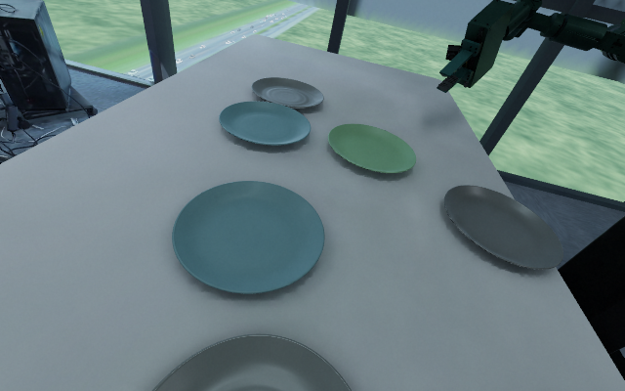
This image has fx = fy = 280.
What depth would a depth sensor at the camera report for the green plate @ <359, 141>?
~606 millimetres

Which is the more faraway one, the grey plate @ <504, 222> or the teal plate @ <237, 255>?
The grey plate

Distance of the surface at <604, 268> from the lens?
~598 millimetres

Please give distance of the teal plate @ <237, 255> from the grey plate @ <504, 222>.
~437 millimetres

